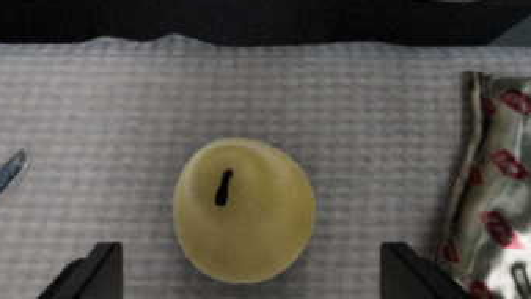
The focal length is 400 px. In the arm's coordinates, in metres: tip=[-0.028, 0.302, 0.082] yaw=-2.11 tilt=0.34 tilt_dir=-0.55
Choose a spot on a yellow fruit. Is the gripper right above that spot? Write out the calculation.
Yellow fruit: at (264, 206)
Spot straight below the gripper: (246, 251)
Gap right in the image: about 0.007 m
Gap up in the image: about 0.019 m
Image right, in the arm's axes = (cos(yaw), sin(yaw)) = (cos(-2.11), sin(-2.11)) = (-0.513, -0.858)
Image up, in the arm's axes = (-sin(yaw), cos(yaw)) = (0.858, -0.513)
Move = gap right * image right + gap up * image up = 0.007 * (-0.513, -0.858) + 0.019 * (0.858, -0.513) = (0.013, -0.016) m
Goal = tip + move = (-0.028, 0.302) + (0.013, -0.016) = (-0.015, 0.286) m
Distance to move = sqrt(0.013^2 + (-0.016)^2) = 0.021 m
Lined up (within 0.02 m)? 0.021 >= 0.02, so no
